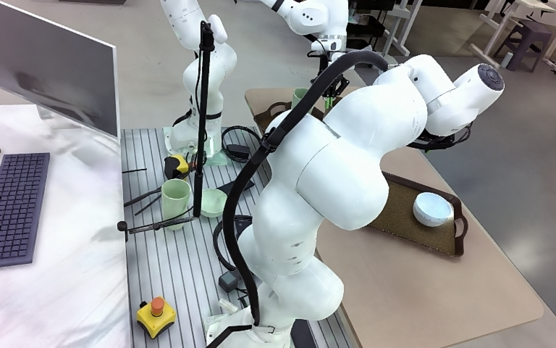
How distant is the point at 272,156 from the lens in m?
0.648

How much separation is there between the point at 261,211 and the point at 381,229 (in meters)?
0.723

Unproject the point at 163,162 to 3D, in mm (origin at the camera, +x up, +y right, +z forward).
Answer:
(42, -432, 1561)

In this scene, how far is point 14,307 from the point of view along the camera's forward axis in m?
1.011

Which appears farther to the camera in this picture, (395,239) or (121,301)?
(395,239)

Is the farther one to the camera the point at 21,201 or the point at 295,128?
the point at 21,201

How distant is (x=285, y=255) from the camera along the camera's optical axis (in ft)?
2.212

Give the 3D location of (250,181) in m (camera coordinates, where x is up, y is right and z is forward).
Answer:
(-0.029, -0.103, 1.572)

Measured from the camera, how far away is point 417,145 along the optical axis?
101.7cm

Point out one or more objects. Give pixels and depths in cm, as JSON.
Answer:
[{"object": "green cup", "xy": [178, 193], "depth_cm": 132.6}, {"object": "emergency stop button", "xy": [161, 320], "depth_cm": 105.9}, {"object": "bowl", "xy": [441, 206], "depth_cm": 136.3}]

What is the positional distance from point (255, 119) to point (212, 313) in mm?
734

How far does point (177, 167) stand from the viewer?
1443 millimetres

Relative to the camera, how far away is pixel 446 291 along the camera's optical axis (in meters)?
1.180

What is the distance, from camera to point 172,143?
5.164 feet

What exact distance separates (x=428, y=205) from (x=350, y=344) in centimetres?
52.0

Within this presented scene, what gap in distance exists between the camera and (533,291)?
2420 mm

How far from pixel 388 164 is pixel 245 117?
1782mm

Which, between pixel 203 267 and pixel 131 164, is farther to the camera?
pixel 131 164
